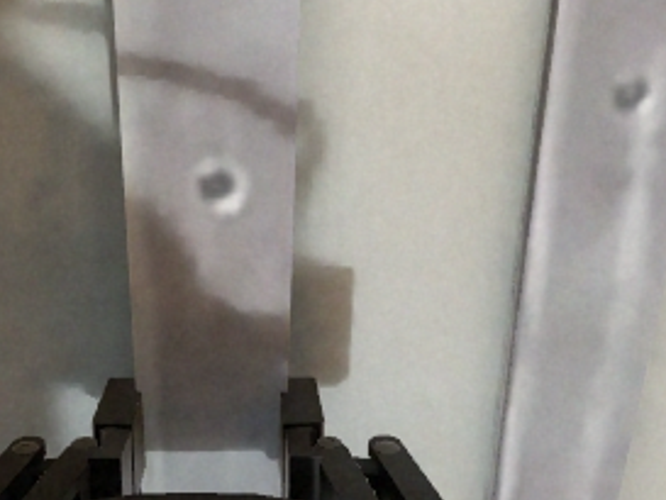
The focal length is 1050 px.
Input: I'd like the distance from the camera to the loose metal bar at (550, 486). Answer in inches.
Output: about 9.5 inches
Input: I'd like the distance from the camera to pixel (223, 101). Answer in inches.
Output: about 7.0 inches
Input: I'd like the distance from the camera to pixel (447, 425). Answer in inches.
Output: about 9.4 inches
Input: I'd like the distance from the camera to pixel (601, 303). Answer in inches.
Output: about 8.7 inches
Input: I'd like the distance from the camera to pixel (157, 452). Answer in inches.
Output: about 8.2 inches
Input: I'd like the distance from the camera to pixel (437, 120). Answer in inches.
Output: about 8.1 inches
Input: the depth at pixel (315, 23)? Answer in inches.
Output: about 7.7 inches
